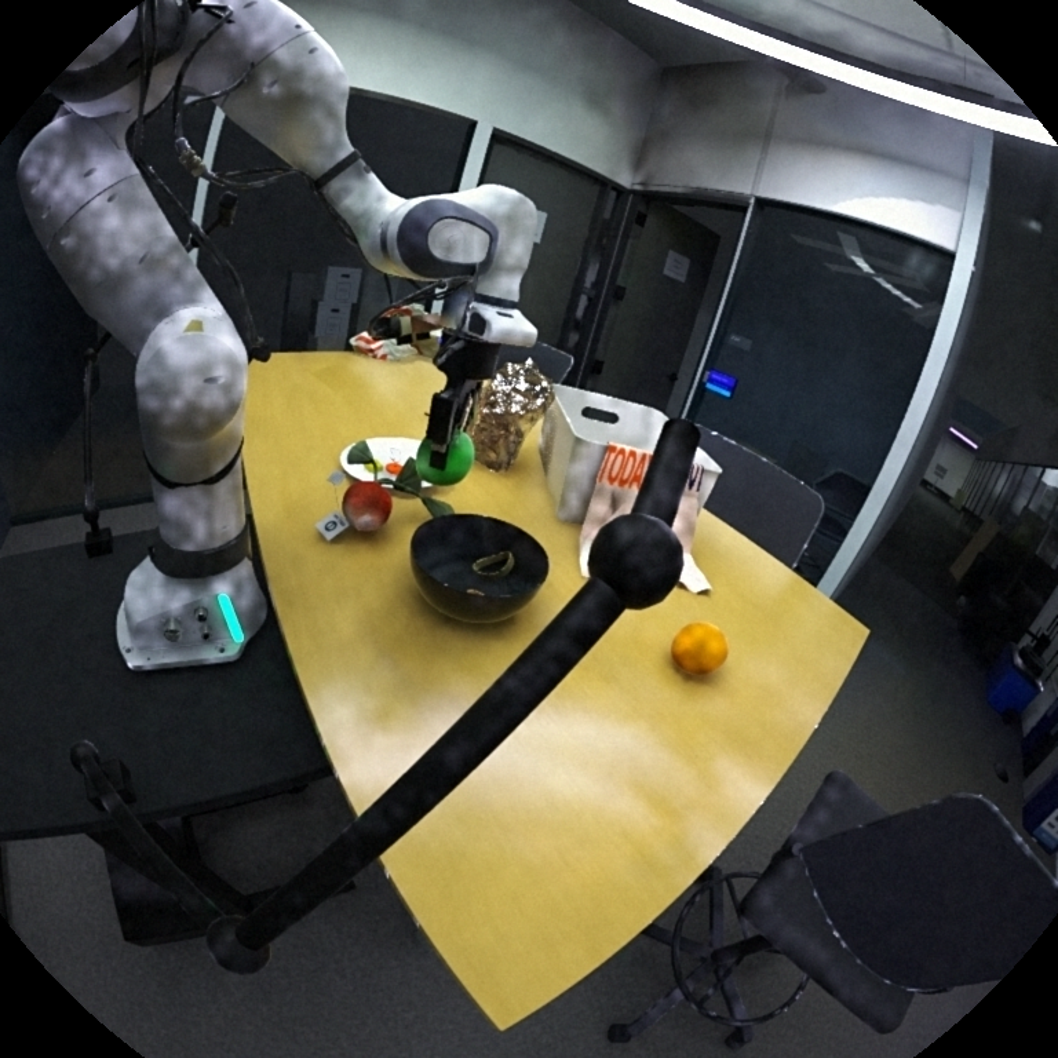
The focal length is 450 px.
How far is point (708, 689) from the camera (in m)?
0.511
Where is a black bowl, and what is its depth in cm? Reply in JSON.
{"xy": [458, 536], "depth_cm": 61.3}
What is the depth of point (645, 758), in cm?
40.7
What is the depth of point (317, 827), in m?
1.010
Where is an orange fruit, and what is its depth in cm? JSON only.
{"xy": [693, 644], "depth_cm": 50.6}
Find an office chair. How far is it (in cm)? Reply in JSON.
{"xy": [823, 900], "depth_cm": 40.3}
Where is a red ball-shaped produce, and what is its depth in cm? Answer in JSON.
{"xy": [365, 498], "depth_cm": 58.0}
